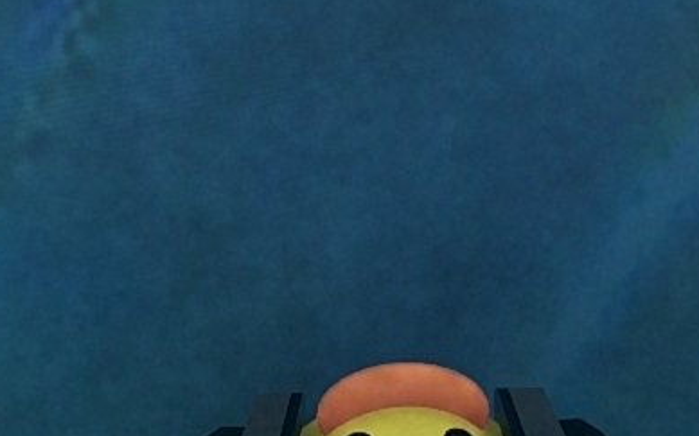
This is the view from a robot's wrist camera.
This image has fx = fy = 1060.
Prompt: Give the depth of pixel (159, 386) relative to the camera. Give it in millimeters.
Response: Estimated at 236 millimeters.

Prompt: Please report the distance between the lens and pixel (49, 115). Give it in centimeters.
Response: Its depth is about 22.6 centimeters.

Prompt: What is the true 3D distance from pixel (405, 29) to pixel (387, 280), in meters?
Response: My estimate is 0.054 meters.

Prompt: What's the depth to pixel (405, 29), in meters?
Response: Its depth is about 0.220 meters.

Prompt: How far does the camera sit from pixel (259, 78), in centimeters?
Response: Close to 22.3 centimeters.

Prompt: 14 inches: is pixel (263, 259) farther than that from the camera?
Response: No.

